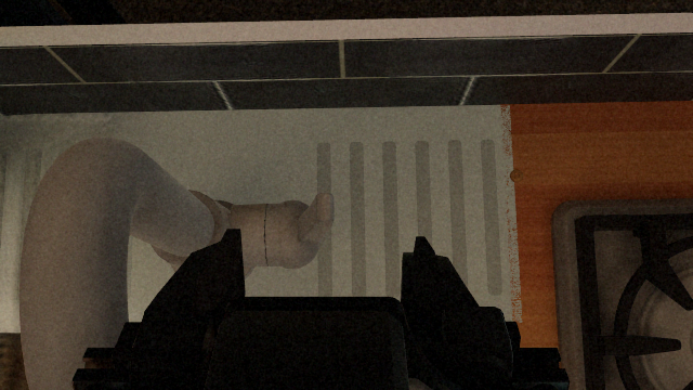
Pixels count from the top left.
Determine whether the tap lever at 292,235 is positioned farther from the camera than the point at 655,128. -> no
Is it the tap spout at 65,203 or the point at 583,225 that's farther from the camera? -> point at 583,225
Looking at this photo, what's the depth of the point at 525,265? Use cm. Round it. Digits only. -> 41
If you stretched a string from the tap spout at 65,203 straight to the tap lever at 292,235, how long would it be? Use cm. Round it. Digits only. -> 17
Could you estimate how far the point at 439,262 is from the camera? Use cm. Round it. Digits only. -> 18
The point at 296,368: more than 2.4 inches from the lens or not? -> yes
